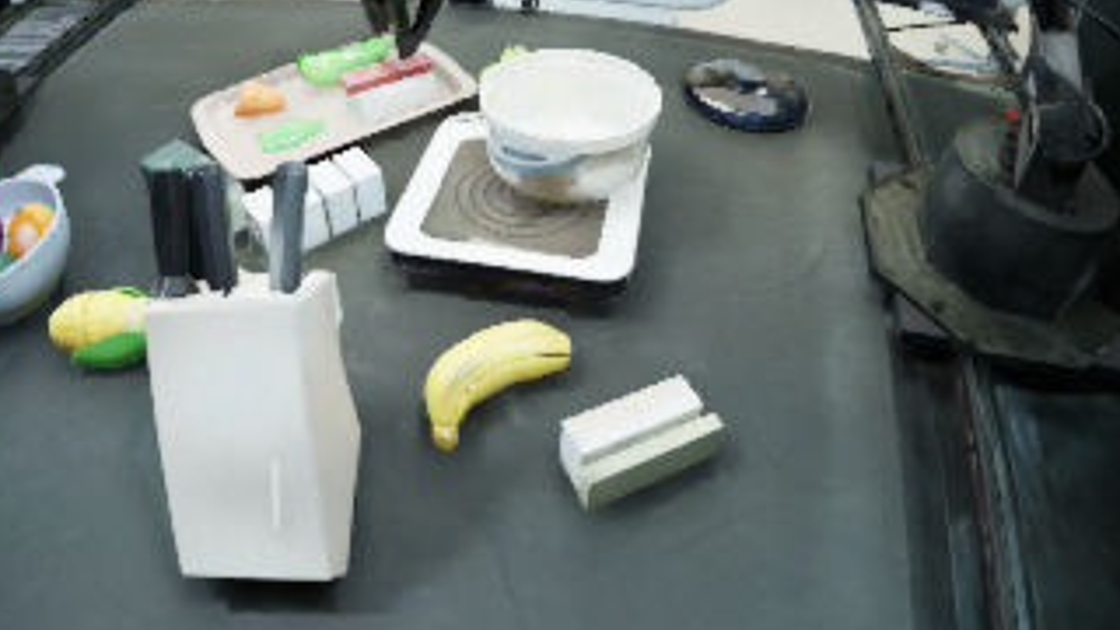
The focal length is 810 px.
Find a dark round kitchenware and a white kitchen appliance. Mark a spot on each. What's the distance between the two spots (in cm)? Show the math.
Dark round kitchenware: at (754, 99), depth: about 65.4 cm
White kitchen appliance: at (463, 201), depth: about 50.9 cm
Offset across the image: about 25.0 cm
Depth offset = 65.4 - 50.9 = 14.5 cm
Distance = sqrt(offset across the image^2 + depth offset^2) = sqrt(25.0^2 + 14.5^2) = 28.9 cm
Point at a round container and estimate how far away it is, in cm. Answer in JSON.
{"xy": [544, 96], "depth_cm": 55.8}
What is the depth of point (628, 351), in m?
0.47
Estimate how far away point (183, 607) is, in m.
0.35
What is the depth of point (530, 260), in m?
0.47
